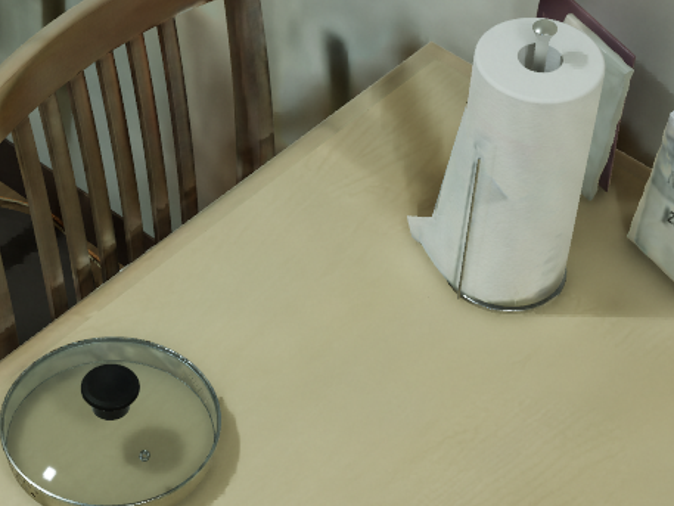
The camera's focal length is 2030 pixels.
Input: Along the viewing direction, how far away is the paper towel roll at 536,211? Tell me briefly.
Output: Maybe 1.95 metres.
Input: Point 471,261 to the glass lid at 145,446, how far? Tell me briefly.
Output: Close to 0.39 metres.
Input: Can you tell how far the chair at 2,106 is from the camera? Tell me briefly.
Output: 2.11 metres, roughly.
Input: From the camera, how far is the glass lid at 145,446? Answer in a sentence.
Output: I'd estimate 1.85 metres.
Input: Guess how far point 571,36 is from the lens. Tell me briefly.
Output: 1.92 metres or so.
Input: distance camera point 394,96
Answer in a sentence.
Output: Point 394,96 sits about 2.28 metres away.
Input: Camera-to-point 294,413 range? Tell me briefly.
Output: Maybe 1.95 metres.
